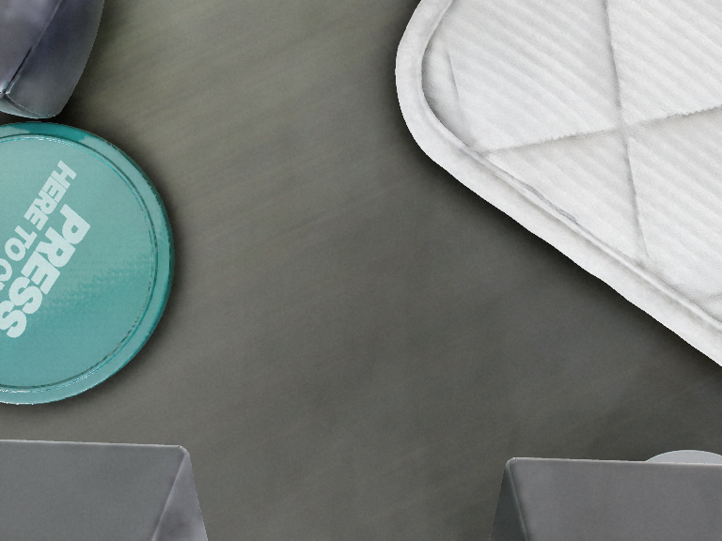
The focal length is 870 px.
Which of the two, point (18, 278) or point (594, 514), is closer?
point (594, 514)

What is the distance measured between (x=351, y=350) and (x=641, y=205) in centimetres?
9.8

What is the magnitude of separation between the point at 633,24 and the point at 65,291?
0.189 metres

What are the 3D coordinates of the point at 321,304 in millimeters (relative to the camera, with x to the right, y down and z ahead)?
(-12, 11, 272)

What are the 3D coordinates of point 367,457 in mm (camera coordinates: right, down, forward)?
(2, 58, 269)

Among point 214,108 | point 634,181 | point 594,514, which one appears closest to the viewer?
point 594,514

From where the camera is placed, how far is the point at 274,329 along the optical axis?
0.272m

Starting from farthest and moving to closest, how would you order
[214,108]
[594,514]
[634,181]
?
1. [214,108]
2. [634,181]
3. [594,514]

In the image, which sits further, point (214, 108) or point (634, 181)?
point (214, 108)

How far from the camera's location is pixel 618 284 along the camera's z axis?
0.833 ft

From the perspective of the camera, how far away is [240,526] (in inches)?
10.59

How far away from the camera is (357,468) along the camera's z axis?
10.60 inches

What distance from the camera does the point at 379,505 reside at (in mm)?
269

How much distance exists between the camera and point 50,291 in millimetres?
267

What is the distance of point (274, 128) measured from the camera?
0.275 m

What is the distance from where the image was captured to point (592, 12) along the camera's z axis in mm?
255

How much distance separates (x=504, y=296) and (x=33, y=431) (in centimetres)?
15.4

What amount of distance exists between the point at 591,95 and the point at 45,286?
175 millimetres

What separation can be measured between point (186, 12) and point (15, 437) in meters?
0.145

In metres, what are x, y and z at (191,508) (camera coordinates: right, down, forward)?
(-0.011, 0.015, 0.055)

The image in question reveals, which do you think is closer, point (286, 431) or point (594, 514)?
point (594, 514)

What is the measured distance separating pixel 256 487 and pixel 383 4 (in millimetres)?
158

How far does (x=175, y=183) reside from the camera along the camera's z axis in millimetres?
275
